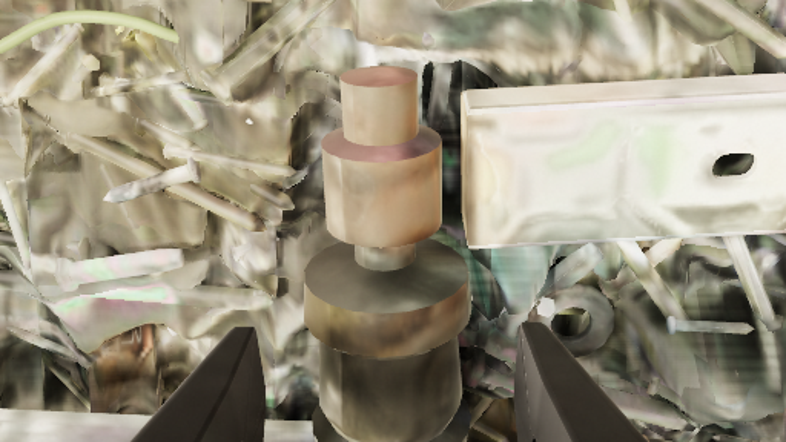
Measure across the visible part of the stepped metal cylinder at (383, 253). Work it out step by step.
Physical size ≈ 1.9 cm
Opposite edges: (318, 253), (459, 253)
Size in the image = 459 - 318 = 141 px
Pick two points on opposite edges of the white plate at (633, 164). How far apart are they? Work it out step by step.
Physical size ≈ 2.1 cm
Opposite edges: (620, 81), (628, 240)
Size in the image = sqrt((628 - 620)^2 + (240 - 81)^2) = 159 px
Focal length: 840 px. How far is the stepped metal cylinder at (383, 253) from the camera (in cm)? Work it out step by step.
Depth = focal length * physical size / size in the image = 840 * 1.9 / 141 = 11.3 cm
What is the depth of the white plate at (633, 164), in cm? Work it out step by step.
Depth = focal length * physical size / size in the image = 840 * 2.1 / 159 = 11.1 cm
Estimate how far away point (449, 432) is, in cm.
11.6
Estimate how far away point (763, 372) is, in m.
0.121
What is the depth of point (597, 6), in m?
0.116
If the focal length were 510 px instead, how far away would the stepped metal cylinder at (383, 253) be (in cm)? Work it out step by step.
Depth = focal length * physical size / size in the image = 510 * 1.9 / 141 = 6.9 cm
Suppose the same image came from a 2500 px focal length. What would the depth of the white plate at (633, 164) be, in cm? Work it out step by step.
Depth = focal length * physical size / size in the image = 2500 * 2.1 / 159 = 33.0 cm
